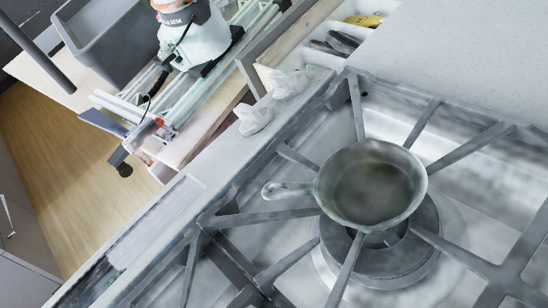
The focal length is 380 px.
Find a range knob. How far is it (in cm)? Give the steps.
Pixel: (253, 119)
Edges: (250, 105), (259, 131)
Size in the image = √((259 − 250)² + (131 − 105)²) = 28 px
True size ≈ 3.7 cm
Depth = focal length × true size / size in the image = 380 × 3.7 / 28 = 50.2 cm
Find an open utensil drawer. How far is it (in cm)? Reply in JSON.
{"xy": [263, 56], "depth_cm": 77.3}
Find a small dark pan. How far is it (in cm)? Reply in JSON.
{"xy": [359, 190], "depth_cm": 36.6}
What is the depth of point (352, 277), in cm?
37.4
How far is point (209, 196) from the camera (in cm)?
45.7
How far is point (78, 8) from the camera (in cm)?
116.2
